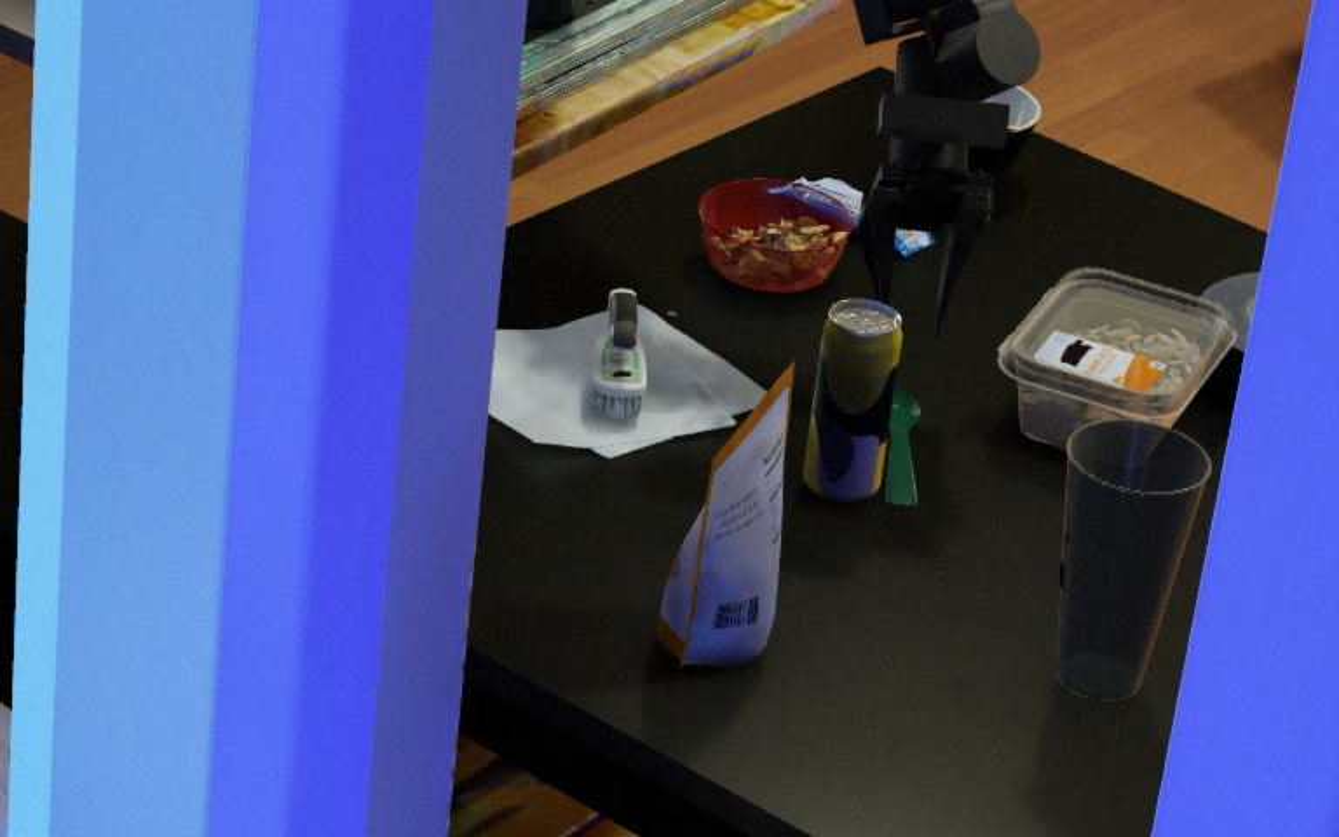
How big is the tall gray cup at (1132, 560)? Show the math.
Physical size ≈ 18.6 cm
Edges: (1125, 697), (1141, 420)
Size in pixels = √((1141 - 1125)² + (697 - 420)²) = 277 px
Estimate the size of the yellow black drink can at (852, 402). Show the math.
Physical size ≈ 14.7 cm
Edges: (838, 503), (867, 300)
Size in pixels = √((867 - 838)² + (503 - 300)²) = 205 px
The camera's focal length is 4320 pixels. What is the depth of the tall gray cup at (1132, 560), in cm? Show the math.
Distance = focal length · physical size / size in pixels = 4320 · 18.6 / 277 = 290.1 cm
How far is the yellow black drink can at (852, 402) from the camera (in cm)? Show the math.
Distance = focal length · physical size / size in pixels = 4320 · 14.7 / 205 = 309.8 cm
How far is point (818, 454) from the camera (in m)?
3.06
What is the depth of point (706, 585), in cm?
281.8
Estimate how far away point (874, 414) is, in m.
3.04
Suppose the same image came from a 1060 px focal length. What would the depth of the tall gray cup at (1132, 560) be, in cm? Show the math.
Distance = focal length · physical size / size in pixels = 1060 · 18.6 / 277 = 71.2 cm
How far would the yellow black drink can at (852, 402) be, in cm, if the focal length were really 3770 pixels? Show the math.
Distance = focal length · physical size / size in pixels = 3770 · 14.7 / 205 = 270.3 cm
